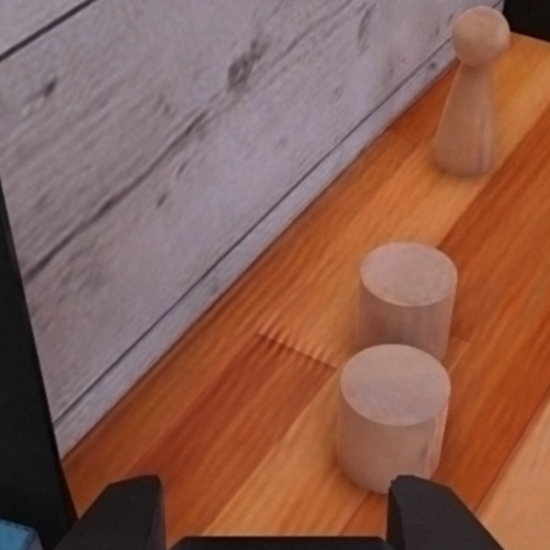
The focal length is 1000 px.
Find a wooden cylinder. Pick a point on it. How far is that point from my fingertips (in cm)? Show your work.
Where the fingertips would meet: pixel (276, 523), depth ≈ 19.7 cm
Wooden cylinder: pixel (403, 404), depth ≈ 26.1 cm
Ahead = object depth − fingertip depth = 26.1 − 19.7 = 6.4 cm
Right of the fingertips ≈ 3.3 cm
Down from the fingertips ≈ -2.0 cm
Total distance = √(ahead² + right² + down²) = √(6.4² + 3.3² + (-2.0)²) = 7.5 cm
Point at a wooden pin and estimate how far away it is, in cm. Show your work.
Location: (480, 39)
Opposite edges: (460, 176), (481, 6)
Apparent size = √((481 − 460)² + (176 − 6)²) = 171 px
Real size ≈ 6.2 cm
Depth = focal length × real size / apparent size = 1000 × 6.2 / 171 = 36.3 cm
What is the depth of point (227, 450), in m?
0.289
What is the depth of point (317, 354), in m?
0.315
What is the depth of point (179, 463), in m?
0.286
